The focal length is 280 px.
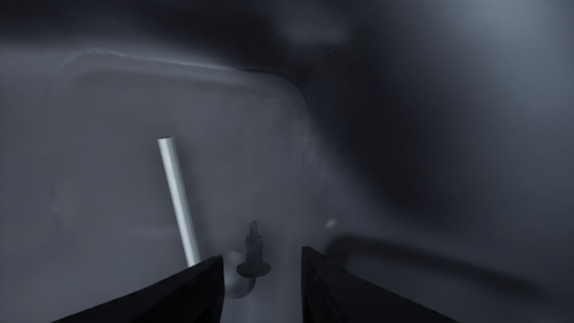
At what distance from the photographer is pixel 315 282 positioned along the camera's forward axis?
51 millimetres

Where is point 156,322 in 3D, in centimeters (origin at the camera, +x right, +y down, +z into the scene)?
(-2.1, 2.6, 4.4)

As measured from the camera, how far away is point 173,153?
0.081 m

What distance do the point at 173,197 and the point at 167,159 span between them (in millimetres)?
12

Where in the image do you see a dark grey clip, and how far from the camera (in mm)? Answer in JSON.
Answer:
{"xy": [257, 268], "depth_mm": 90}

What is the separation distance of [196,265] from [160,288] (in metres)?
0.018

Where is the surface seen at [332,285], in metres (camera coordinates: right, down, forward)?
(0.007, 0.020, 0.044)

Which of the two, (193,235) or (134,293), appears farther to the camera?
(193,235)

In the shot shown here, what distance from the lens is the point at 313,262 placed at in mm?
61

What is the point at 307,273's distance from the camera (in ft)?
0.205

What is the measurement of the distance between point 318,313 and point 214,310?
38 millimetres

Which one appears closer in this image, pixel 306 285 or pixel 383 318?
pixel 383 318

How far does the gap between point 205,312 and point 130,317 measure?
3.7 cm

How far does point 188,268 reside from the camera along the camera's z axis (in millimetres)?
67

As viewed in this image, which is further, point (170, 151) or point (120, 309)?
point (170, 151)

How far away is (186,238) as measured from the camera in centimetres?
8.8

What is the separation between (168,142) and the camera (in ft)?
0.262

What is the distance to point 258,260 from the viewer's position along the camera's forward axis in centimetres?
9.0
